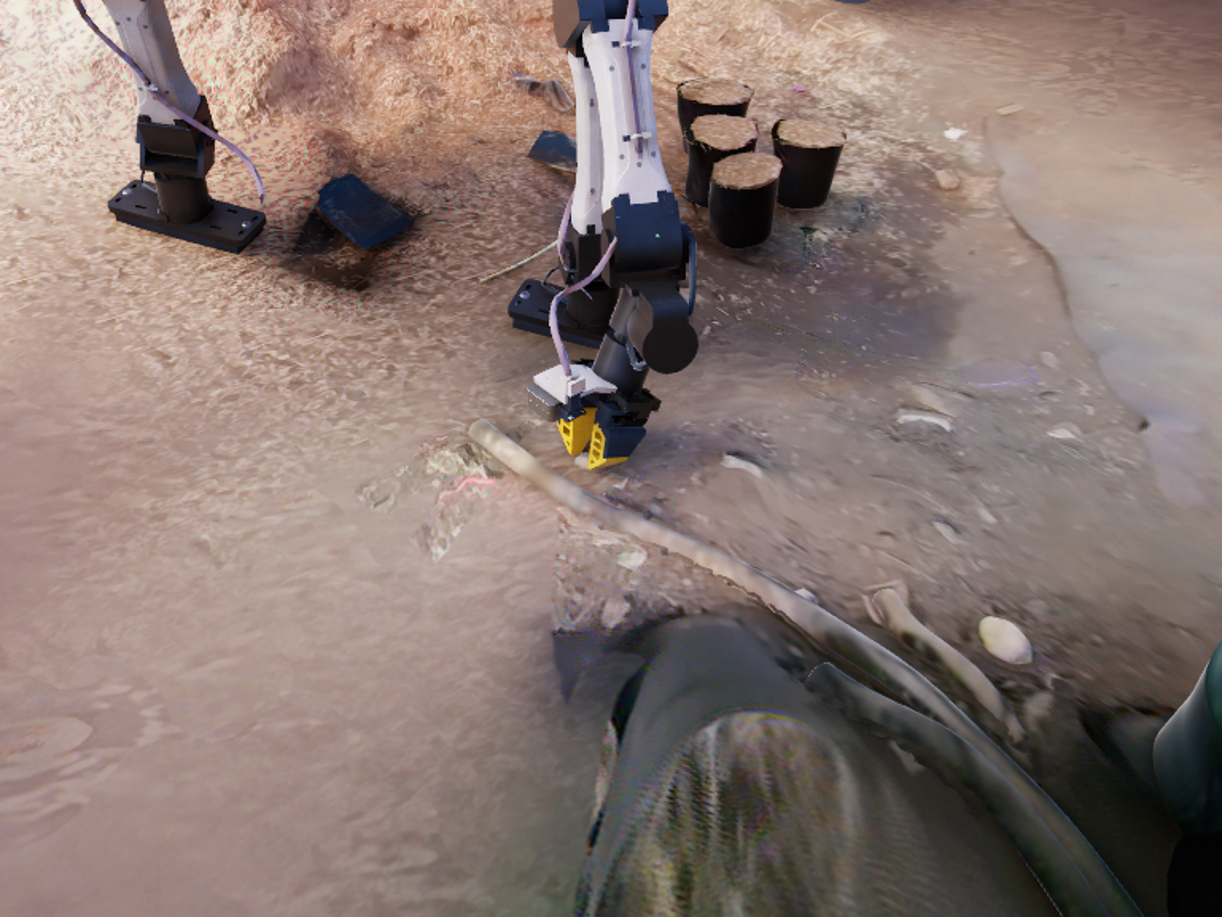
Figure out the length of the filled black container near (748, 198). Give it in meters. Approx. 0.128m
Camera distance of the long stick near (867, 704)? Give it in meters. Approx. 1.061m
is the filled black container near (748, 198) thinner than 0.05m across
Return a boolean. False
what is distance between the round cream stone near (1012, 650) and the stick near (976, 677)
Give it in meters. Approx. 0.071m
